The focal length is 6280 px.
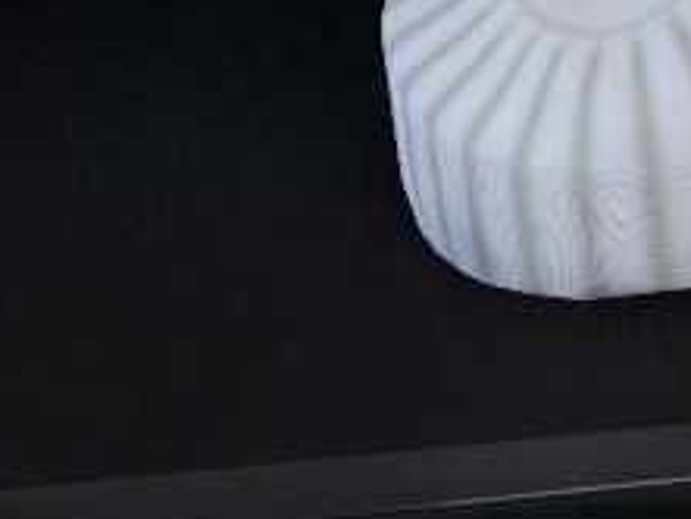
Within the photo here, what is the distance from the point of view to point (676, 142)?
4.384 ft

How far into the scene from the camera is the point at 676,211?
1349 mm

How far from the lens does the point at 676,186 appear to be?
134.4 centimetres

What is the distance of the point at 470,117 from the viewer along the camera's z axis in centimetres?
134.9

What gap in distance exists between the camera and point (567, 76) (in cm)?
133.8

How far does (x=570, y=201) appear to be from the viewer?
1350mm
